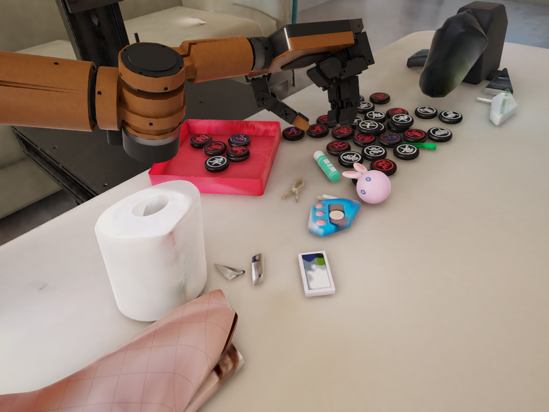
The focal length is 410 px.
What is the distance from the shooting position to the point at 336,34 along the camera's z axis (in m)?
0.57

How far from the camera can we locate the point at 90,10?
103.3cm

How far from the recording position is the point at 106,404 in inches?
13.95

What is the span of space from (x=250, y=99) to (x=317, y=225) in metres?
0.62

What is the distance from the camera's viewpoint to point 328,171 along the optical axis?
0.68 meters

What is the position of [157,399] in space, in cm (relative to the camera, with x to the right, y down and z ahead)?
(-10.2, 17.0, 35.9)

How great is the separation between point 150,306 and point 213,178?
0.825 ft

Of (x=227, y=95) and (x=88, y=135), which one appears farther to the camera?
(x=227, y=95)

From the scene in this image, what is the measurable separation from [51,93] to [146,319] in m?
0.28

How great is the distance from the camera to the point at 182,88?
517 mm

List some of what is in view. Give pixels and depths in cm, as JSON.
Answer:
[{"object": "blue gadget", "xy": [342, 215], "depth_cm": 59.1}, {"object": "small silvery block", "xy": [259, 263], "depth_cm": 53.6}, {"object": "white paper roll", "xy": [161, 270], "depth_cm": 44.6}, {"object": "green glue stick", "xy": [321, 160], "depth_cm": 70.7}]

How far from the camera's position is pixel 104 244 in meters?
0.43

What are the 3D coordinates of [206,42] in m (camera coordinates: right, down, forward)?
(-0.086, -0.206, 0.516)

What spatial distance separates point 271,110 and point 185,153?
20.2cm

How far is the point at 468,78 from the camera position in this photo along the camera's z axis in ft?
3.06

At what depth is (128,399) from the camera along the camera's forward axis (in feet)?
1.17

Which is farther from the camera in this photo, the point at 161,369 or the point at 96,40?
the point at 96,40

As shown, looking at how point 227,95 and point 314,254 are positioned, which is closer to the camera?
point 314,254
